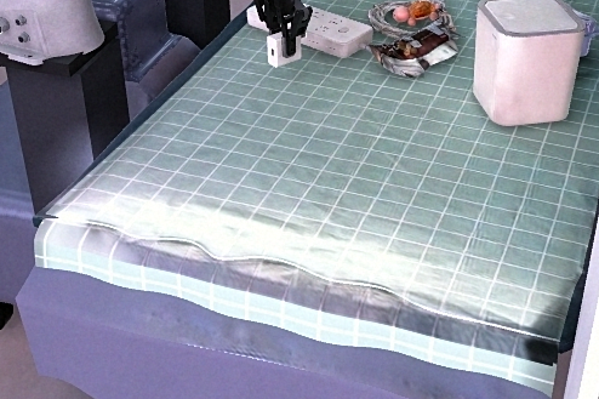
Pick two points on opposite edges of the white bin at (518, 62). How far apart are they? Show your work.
Real size: about 16.4 cm
Opposite edges: (475, 57), (578, 62)
Size in the image = sqrt((578 - 475)^2 + (62 - 57)^2) = 103 px
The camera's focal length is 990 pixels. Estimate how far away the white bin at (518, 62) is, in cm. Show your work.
Distance from the camera = focal length * real size / size in the image = 990 * 16.4 / 103 = 157.6 cm
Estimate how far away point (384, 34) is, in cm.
179.0
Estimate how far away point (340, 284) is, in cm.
122.2
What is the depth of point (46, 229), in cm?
130.0
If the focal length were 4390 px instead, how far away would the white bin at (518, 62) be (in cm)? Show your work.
Distance from the camera = focal length * real size / size in the image = 4390 * 16.4 / 103 = 699.0 cm
